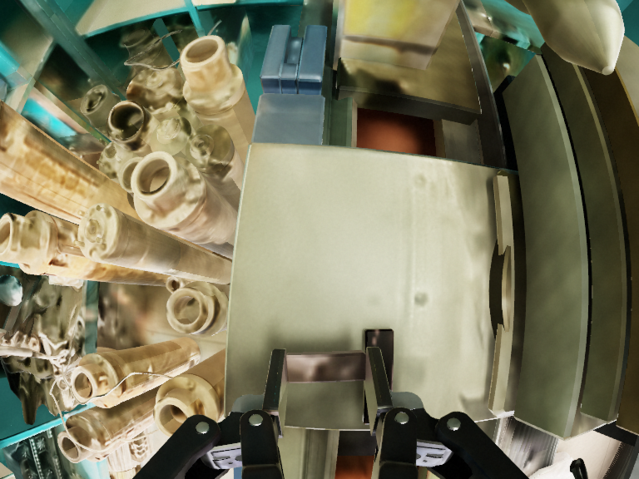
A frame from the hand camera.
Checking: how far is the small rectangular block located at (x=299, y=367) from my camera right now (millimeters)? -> 132 mm
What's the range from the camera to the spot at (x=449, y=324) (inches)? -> 7 in
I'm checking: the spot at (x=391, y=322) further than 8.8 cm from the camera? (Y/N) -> Y
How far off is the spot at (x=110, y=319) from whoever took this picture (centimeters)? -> 101 cm
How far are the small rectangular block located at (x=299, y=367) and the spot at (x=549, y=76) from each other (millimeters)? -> 226 mm
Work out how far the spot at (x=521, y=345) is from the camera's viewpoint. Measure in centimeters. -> 16 cm
